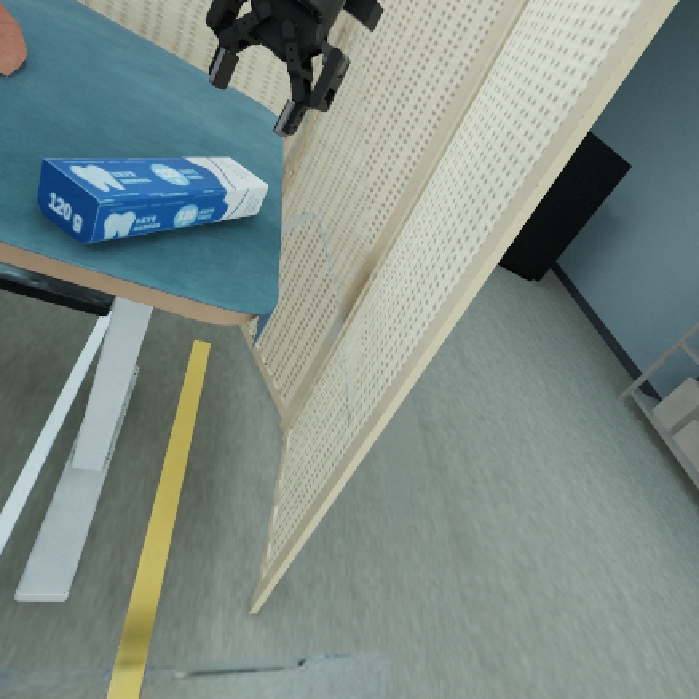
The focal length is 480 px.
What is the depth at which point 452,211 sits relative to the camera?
0.750 meters

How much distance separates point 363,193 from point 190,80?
39.1cm

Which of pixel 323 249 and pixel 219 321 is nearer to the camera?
pixel 219 321

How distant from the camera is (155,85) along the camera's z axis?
2.718ft

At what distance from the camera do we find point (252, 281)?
544mm

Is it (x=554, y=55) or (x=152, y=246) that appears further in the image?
(x=554, y=55)

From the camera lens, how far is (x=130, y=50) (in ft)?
2.912

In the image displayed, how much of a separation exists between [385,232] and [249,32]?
0.563m

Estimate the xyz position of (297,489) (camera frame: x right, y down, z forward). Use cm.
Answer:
(-9.0, 29.2, 103.2)

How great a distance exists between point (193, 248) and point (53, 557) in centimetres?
69.7

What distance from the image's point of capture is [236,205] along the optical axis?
598 mm

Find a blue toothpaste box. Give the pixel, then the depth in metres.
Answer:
(71, 184), 0.449 metres

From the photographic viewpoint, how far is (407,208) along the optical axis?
1.010m

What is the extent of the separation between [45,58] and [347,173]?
631 millimetres

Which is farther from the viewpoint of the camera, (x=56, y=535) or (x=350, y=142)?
(x=350, y=142)

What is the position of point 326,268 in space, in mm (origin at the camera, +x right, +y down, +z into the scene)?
(-34, -203, 1272)

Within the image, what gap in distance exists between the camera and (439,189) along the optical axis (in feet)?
2.839

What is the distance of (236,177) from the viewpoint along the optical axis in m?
0.598
